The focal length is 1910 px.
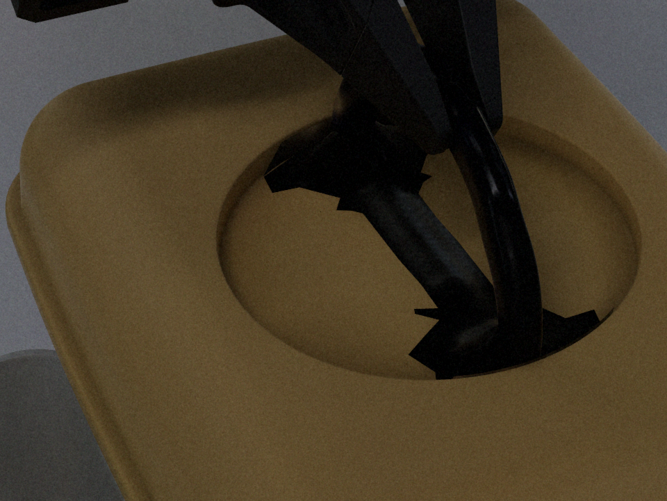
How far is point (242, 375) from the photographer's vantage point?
1.560 ft

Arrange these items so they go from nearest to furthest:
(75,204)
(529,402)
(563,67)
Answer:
(529,402)
(75,204)
(563,67)

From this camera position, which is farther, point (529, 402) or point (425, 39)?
point (425, 39)

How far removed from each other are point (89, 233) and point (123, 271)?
0.02 metres

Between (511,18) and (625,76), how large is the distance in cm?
38.6

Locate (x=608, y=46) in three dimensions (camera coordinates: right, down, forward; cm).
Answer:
(14.2, -10.5, 98.2)

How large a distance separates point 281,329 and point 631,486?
0.340ft

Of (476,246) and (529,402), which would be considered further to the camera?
(476,246)

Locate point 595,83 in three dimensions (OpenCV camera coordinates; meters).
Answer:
(0.079, -0.050, 0.574)

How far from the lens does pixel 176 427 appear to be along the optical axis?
0.48 meters

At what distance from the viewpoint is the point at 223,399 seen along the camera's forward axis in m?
0.47

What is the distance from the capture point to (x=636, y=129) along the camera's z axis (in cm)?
55.5

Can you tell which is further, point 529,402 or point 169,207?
point 169,207

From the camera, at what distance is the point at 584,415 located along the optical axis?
465mm

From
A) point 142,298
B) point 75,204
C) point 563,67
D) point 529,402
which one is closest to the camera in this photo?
point 529,402

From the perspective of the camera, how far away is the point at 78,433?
695 mm

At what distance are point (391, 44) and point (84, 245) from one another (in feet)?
0.36

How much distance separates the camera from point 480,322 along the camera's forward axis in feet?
1.62

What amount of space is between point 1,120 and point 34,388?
28.9 centimetres

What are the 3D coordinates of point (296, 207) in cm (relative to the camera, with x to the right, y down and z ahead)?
(-1.0, -1.2, 53.6)

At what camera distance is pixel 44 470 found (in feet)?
2.34

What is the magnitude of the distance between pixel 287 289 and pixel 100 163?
0.07 metres

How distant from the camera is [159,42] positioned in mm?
982
